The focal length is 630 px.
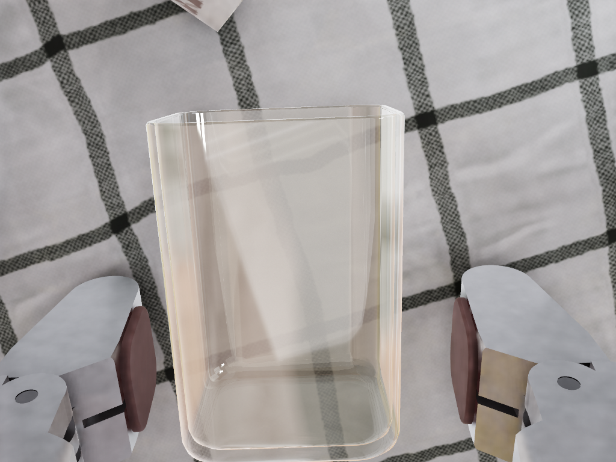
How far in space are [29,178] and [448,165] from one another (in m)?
0.140

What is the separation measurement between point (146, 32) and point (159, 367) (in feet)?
0.377

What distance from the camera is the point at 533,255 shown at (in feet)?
0.711

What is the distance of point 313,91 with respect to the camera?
20.4cm

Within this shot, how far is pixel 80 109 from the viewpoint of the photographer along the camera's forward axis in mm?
206

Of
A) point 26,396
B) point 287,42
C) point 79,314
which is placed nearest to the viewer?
point 26,396

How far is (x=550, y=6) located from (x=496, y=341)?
0.109 m

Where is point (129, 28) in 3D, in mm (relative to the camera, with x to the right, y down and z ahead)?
(-56, -64, 199)

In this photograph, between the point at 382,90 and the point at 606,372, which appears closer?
the point at 606,372

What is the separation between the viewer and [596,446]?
0.124 metres

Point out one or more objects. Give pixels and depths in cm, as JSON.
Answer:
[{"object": "clear glass", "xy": [237, 277], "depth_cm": 15.9}]

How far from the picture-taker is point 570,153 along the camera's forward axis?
0.209 meters

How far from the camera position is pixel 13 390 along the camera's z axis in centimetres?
14.6

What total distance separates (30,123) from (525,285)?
0.539 ft

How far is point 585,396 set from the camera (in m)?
0.138

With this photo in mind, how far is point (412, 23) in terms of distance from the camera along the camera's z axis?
198mm

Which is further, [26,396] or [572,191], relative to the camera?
[572,191]

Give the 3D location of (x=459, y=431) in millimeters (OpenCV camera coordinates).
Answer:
(56, 74, 233)
